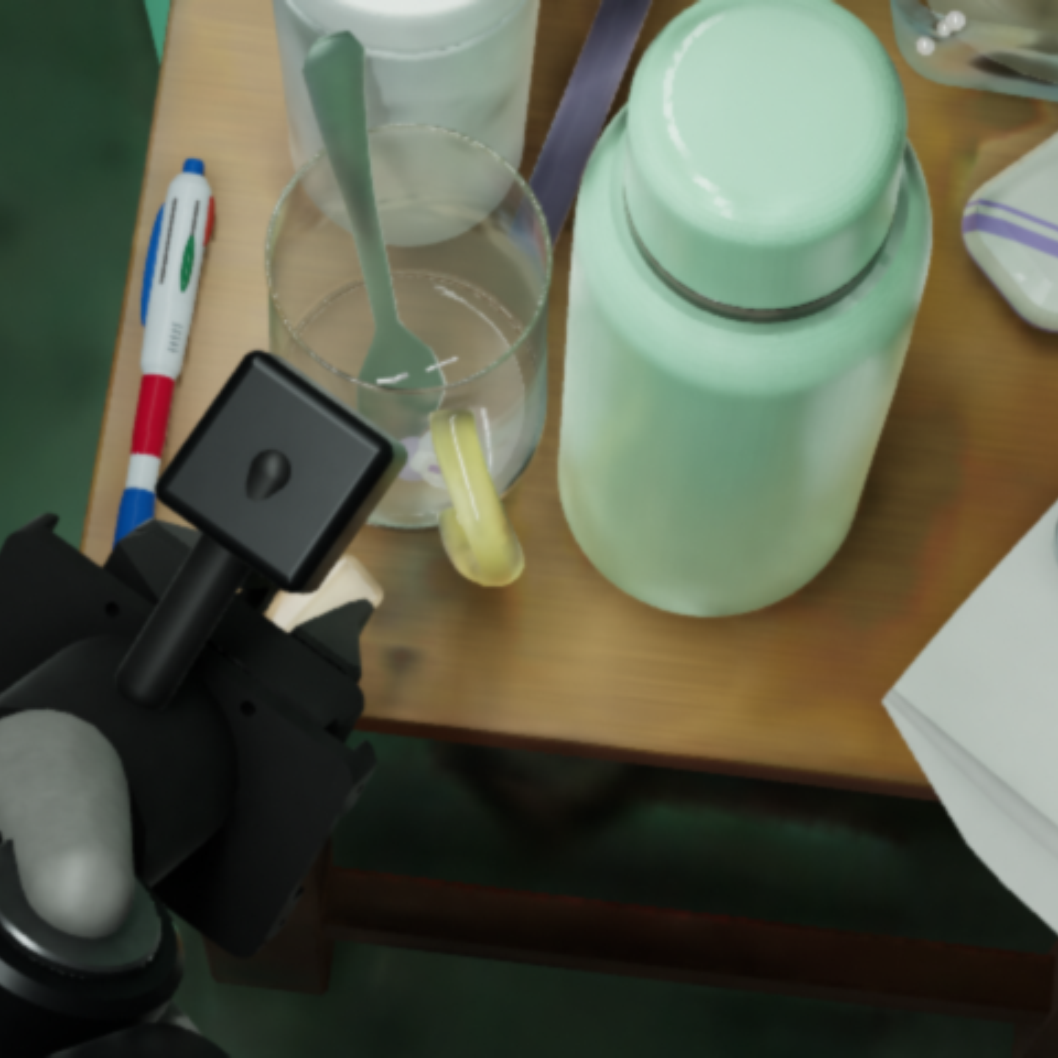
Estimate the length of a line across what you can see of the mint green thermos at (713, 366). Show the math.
Actual size: about 8.0 cm
Opposite edges: (566, 349), (895, 387)
Size in the image = sqrt((895 - 566)^2 + (387 - 349)^2) = 331 px
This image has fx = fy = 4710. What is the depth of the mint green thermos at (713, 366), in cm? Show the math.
Depth = focal length * actual size / size in the image = 4710 * 8.0 / 331 = 113.8 cm
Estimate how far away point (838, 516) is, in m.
1.21
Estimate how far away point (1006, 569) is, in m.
1.25
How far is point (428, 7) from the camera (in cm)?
110.2
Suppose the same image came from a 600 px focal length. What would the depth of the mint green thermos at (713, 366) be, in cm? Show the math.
Depth = focal length * actual size / size in the image = 600 * 8.0 / 331 = 14.5 cm
